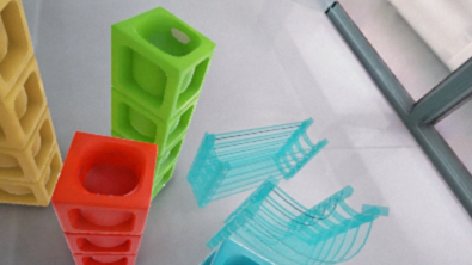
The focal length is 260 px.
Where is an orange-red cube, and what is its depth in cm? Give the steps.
Position in the image: (93, 210)
Edge pixels: (95, 232), (111, 137)
Size in the image = sqrt((111 - 95)^2 + (232 - 137)^2) = 96 px
Actual size: about 5.8 cm
Depth = focal length * actual size / size in the image = 260 * 5.8 / 96 = 15.7 cm
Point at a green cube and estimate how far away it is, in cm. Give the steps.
Position in the image: (166, 50)
Edge pixels: (111, 29), (201, 89)
Size in the image = sqrt((201 - 111)^2 + (89 - 29)^2) = 108 px
Actual size: about 6.7 cm
Depth = focal length * actual size / size in the image = 260 * 6.7 / 108 = 16.1 cm
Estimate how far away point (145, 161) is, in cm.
15.4
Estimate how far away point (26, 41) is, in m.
0.150
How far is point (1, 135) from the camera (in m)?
0.163
